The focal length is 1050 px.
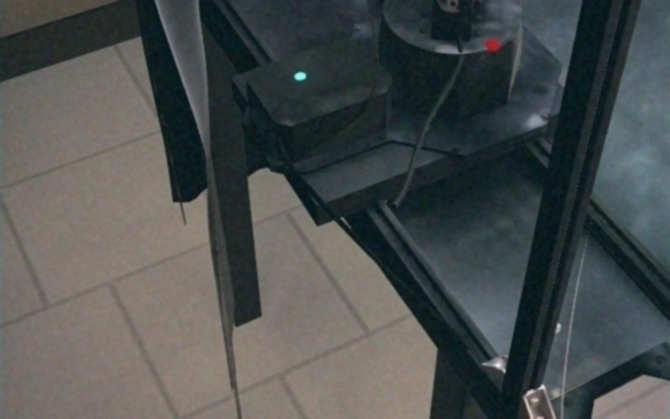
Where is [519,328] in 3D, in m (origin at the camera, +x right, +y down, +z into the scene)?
(0.125, 0.080, 0.709)

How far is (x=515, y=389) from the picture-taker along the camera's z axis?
2.469 feet

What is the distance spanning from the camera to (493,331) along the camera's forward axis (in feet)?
2.779

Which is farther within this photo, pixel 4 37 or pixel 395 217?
pixel 4 37

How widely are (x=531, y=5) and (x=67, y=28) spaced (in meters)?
1.317

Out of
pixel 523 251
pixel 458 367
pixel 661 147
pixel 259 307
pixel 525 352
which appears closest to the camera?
pixel 525 352

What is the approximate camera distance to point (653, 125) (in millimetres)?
1002

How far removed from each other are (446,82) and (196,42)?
0.252 metres

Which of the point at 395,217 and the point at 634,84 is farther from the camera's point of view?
the point at 634,84

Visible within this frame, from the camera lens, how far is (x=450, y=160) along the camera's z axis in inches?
36.43

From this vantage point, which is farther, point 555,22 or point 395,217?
point 555,22

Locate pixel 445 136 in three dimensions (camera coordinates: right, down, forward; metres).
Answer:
(0.098, -0.064, 0.928)

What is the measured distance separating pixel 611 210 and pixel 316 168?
0.266 meters

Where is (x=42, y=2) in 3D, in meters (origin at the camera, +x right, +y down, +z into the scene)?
(-0.593, -0.419, 2.124)

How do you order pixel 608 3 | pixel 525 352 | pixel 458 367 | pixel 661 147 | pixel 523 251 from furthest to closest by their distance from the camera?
pixel 661 147 → pixel 523 251 → pixel 458 367 → pixel 525 352 → pixel 608 3

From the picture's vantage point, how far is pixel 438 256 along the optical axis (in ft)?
2.951

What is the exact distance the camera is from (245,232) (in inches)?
63.40

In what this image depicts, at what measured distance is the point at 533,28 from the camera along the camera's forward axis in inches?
43.28

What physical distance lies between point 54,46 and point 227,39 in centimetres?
121.3

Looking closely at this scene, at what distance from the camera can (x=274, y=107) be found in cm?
89.1

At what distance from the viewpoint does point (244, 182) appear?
5.026ft

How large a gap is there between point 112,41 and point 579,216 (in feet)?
5.900

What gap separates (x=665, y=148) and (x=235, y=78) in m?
0.409
